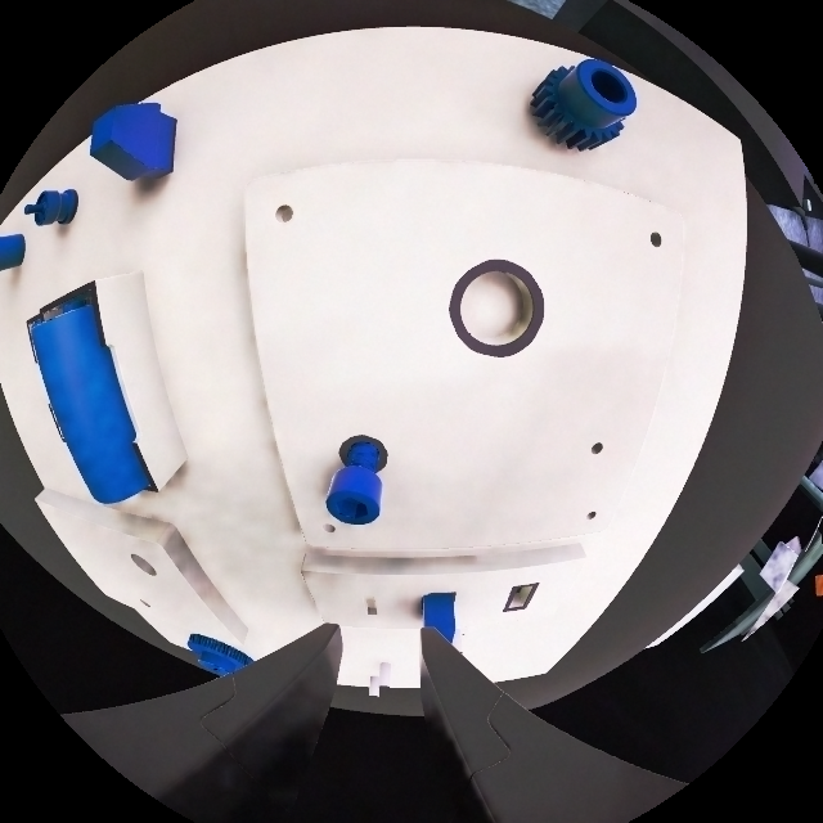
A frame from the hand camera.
Question: Give the depth of the point at [552, 471] relative to the camera.
Answer: 8.7 cm

Question: Say the depth of the point at [289, 575].
Answer: 12.4 cm

Question: Is the point at [506, 652] less than 30 cm from where the fingers end? (yes/no)
Answer: yes

Question: In the eye-in-hand camera, how far vertically is the point at [552, 471] from the gripper's approach line?
Answer: 4.1 cm up

Question: Exercise: find the lateral displacement from the fingertips to the point at [289, 575].
Answer: 4.6 cm to the left

Question: Sideways move to line up with the point at [552, 471], please.
Answer: 5.0 cm to the right

